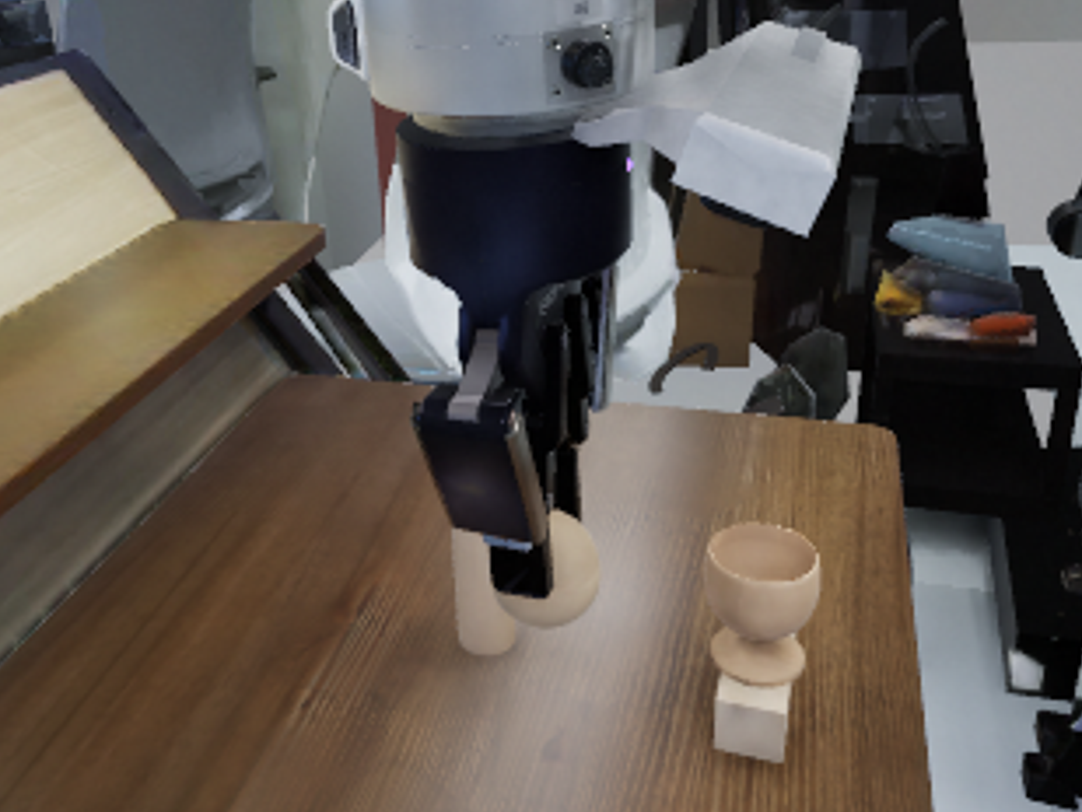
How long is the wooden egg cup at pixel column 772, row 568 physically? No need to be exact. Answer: around 7 centimeters
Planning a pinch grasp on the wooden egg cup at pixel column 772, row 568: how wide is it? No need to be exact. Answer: 4 centimeters or so.
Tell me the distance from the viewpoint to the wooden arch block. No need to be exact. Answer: 48 centimeters from the camera.
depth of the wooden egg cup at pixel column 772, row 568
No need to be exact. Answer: It's 50 centimeters away.
